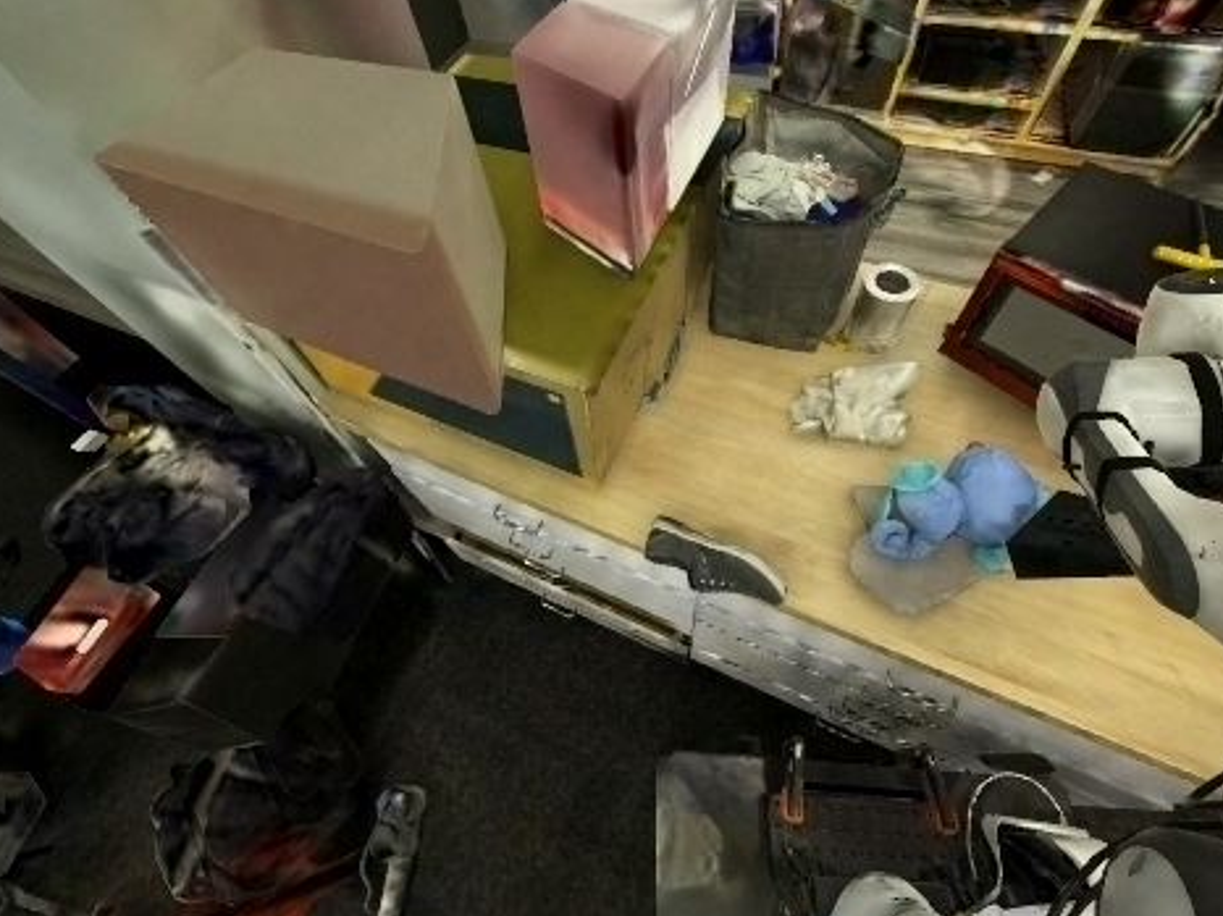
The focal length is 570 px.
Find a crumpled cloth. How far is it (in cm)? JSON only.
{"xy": [772, 195], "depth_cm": 103.5}
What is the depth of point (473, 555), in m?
1.66
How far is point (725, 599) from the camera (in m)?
1.04
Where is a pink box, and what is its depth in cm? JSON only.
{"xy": [586, 143], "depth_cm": 74.7}
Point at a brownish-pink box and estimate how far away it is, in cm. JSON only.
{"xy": [397, 203], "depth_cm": 58.1}
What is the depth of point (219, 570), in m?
1.16
